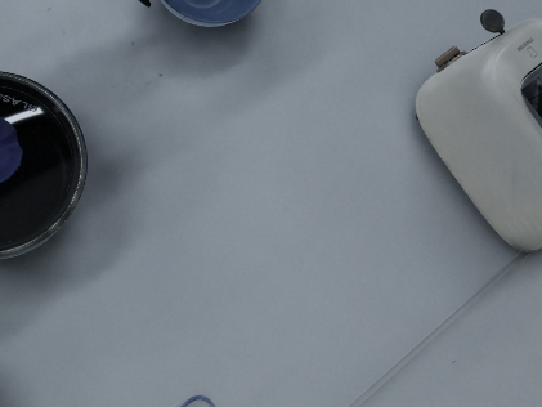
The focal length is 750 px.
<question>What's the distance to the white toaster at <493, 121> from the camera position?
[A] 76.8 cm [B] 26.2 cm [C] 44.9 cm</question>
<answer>[A] 76.8 cm</answer>
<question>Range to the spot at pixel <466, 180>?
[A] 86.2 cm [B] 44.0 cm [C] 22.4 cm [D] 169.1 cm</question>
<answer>[A] 86.2 cm</answer>
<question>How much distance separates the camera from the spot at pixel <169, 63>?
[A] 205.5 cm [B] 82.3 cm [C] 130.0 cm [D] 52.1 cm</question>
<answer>[B] 82.3 cm</answer>
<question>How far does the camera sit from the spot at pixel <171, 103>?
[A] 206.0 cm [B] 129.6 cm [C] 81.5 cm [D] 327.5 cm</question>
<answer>[C] 81.5 cm</answer>
